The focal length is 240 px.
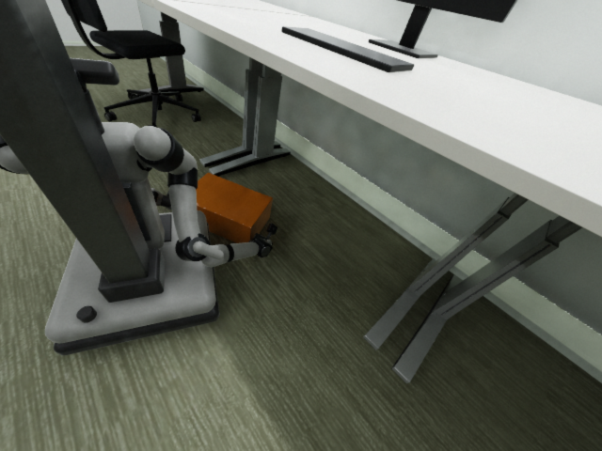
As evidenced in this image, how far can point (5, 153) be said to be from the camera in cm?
44.4

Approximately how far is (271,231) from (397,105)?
2.505 feet

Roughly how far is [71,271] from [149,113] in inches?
67.35

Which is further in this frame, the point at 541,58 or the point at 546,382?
the point at 546,382

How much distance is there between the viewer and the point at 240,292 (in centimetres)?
99.5

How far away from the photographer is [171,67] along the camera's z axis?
2090 mm

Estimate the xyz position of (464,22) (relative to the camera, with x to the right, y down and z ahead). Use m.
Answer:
(0.610, -0.774, 0.958)

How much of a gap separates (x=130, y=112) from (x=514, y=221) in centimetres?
262.6

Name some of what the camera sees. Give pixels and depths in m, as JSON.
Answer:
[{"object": "keyboard", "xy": [358, 54], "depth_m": 0.642}]

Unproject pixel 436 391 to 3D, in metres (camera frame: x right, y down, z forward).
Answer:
(0.490, 0.612, 0.916)

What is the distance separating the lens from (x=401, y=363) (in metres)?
0.910

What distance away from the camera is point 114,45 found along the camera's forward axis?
1.420 meters

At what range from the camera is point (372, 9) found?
114.4 cm

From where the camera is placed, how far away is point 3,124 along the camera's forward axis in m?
0.311

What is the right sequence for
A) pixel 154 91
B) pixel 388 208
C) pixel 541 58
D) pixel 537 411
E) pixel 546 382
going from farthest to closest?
1. pixel 154 91
2. pixel 388 208
3. pixel 546 382
4. pixel 537 411
5. pixel 541 58

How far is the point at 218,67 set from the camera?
85.05 inches

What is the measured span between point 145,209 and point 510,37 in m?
1.358

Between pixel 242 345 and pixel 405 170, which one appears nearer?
pixel 242 345
